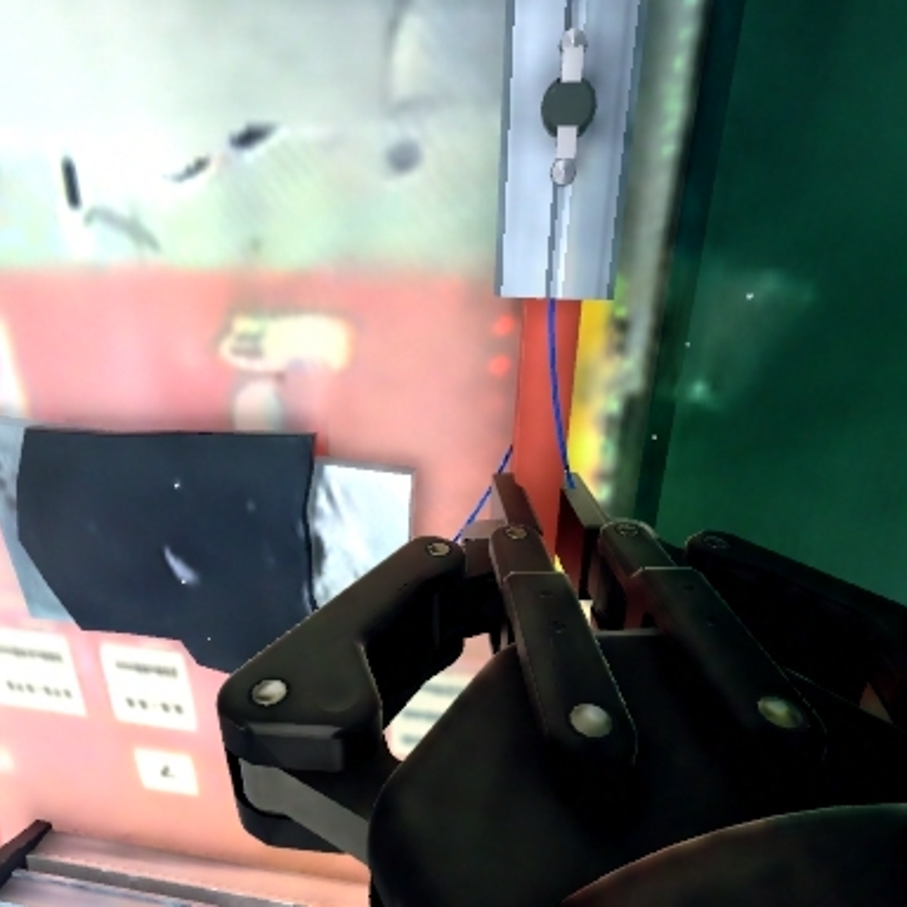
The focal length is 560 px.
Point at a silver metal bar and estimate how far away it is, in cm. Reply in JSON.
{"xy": [551, 149], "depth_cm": 12.4}
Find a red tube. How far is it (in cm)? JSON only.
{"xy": [532, 454], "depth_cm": 15.5}
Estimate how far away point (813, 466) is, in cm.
18.4
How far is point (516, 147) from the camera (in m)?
0.12
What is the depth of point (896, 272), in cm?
16.2
